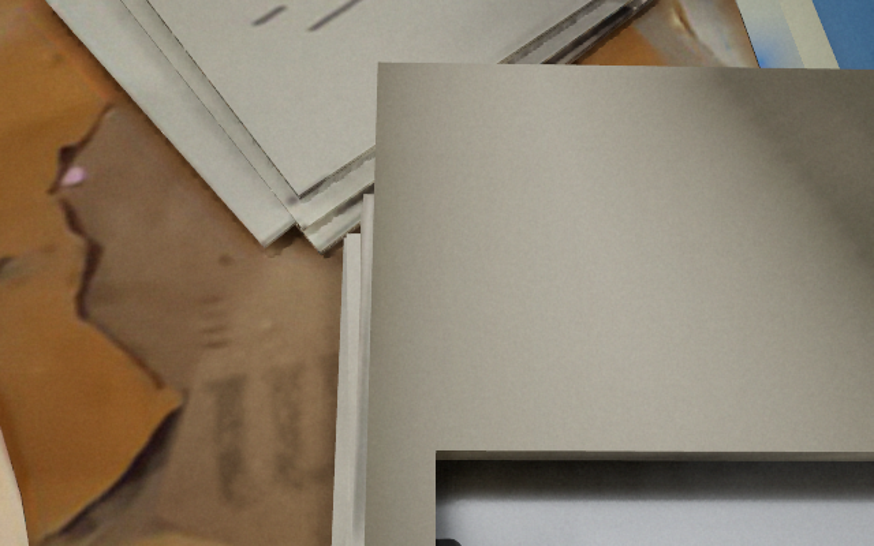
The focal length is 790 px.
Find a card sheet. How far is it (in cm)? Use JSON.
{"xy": [215, 164], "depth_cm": 24.2}
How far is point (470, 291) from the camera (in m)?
0.11
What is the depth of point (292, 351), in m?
0.23
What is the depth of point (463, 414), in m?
0.11
